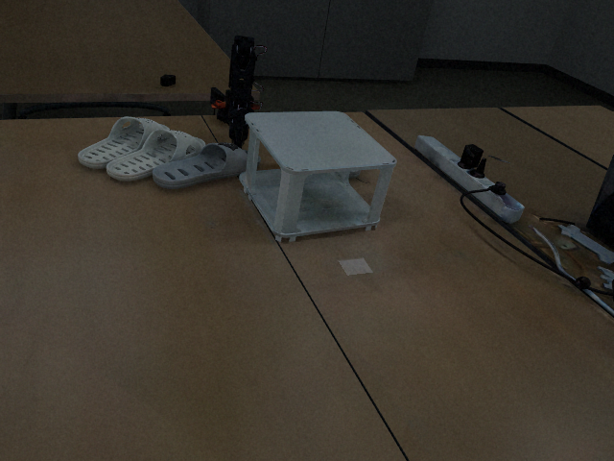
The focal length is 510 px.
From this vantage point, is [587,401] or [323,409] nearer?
[323,409]

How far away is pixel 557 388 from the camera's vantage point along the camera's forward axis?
78.4 cm

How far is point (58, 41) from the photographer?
71.76 inches

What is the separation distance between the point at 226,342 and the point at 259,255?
0.740 feet

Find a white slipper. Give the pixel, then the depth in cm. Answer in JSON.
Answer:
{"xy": [137, 159], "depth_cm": 117.2}

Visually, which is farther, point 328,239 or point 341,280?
point 328,239

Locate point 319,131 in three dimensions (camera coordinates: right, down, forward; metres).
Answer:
(0.027, -0.209, 1.067)

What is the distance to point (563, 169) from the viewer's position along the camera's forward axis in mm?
1496

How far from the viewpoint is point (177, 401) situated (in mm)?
668

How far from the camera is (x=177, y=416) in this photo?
65.1cm

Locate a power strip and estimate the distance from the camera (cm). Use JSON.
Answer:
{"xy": [507, 214], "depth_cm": 116.6}

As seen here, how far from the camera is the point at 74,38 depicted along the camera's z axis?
1877 millimetres

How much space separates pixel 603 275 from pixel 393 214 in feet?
1.469

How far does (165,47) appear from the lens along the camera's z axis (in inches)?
76.75

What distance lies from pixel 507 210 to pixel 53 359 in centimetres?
96.1

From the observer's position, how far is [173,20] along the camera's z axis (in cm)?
230.3

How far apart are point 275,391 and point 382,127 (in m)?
1.086

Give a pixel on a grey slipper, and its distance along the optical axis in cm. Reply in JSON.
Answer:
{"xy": [209, 162], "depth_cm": 119.8}

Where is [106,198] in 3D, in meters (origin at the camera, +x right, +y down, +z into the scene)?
(-0.411, -0.066, 1.039)

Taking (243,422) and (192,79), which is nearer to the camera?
(243,422)
